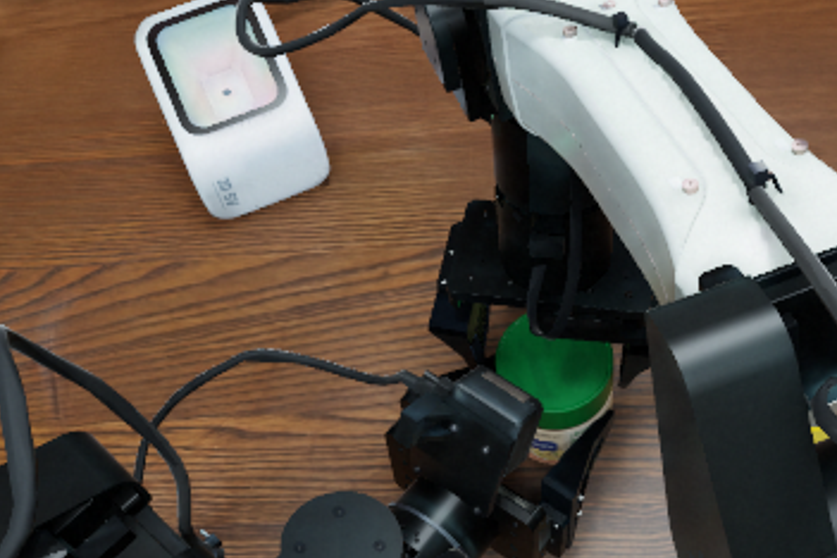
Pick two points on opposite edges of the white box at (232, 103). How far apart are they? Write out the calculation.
Actual size ≈ 13.9 cm
Edge pixels: (189, 2), (275, 202)
Apparent size = √((275 - 189)² + (202 - 2)²) = 218 px
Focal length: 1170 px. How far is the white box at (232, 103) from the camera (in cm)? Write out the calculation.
Distance from the camera = focal length × actual size / apparent size = 1170 × 13.9 / 218 = 74.6 cm
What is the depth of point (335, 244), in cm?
79.5
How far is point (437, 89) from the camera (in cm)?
85.0
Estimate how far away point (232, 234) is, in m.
0.80
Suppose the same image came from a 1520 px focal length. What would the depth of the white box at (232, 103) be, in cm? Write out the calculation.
Distance from the camera = focal length × actual size / apparent size = 1520 × 13.9 / 218 = 96.9 cm
